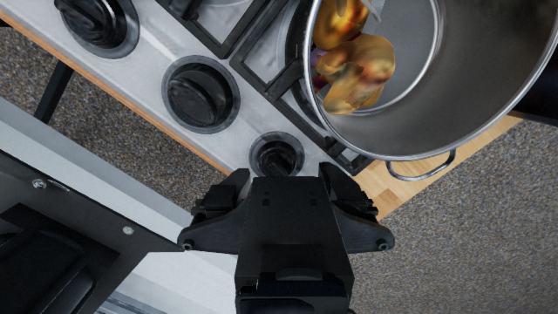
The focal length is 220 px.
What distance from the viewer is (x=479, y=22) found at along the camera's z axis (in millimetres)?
109

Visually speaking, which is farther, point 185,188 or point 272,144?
point 185,188

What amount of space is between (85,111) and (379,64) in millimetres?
922

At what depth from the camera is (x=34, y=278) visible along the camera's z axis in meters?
0.16

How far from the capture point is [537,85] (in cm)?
14.7

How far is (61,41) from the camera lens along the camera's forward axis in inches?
6.11

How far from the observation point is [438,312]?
125.3 cm

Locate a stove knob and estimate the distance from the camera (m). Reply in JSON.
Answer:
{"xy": [276, 160], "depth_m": 0.182}

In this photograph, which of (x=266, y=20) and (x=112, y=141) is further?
(x=112, y=141)

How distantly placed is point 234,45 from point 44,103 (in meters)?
0.70

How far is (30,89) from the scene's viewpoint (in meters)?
0.69

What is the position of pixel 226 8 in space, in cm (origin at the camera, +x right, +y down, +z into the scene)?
(-3.5, -9.8, 14.7)

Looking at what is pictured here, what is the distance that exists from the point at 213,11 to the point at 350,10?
0.312 ft

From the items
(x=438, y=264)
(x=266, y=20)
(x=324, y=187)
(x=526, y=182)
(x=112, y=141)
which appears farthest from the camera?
(x=438, y=264)

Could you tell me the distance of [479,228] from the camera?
967 mm

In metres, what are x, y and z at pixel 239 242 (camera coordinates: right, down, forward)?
(-0.019, 0.040, 0.105)

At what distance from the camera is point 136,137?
0.77m

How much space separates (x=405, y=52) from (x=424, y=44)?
0.037 ft
